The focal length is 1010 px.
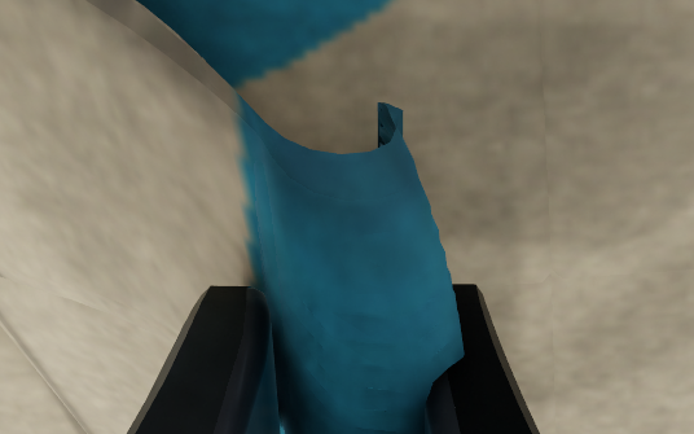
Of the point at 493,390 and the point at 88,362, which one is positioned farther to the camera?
the point at 88,362

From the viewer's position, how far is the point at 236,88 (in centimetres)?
11.8

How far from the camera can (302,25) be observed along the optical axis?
11.2 centimetres

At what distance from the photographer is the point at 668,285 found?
133mm

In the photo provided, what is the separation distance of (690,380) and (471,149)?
0.053 meters

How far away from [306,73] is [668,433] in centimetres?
8.2

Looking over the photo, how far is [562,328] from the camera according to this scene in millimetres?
139

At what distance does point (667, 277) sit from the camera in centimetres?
13.2

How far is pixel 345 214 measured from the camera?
7.0 centimetres

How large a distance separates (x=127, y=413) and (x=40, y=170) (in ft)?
0.157

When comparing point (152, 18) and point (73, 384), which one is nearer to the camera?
point (152, 18)

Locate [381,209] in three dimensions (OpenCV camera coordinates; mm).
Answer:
(2, -1, 71)

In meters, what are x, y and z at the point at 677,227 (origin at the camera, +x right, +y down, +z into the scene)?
(0.042, 0.001, 0.126)

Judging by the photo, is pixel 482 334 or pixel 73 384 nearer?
pixel 482 334

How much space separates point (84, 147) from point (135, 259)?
0.014 m

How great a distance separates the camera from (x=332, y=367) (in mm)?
72

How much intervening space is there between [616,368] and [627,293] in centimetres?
1.5

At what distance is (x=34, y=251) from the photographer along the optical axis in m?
0.120

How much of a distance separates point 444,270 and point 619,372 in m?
0.080

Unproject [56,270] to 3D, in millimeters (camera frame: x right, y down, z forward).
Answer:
(-34, 6, 120)

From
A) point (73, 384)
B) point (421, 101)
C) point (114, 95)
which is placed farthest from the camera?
point (73, 384)

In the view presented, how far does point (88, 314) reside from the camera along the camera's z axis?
0.125m

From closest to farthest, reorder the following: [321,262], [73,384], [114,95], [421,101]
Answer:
1. [321,262]
2. [114,95]
3. [421,101]
4. [73,384]
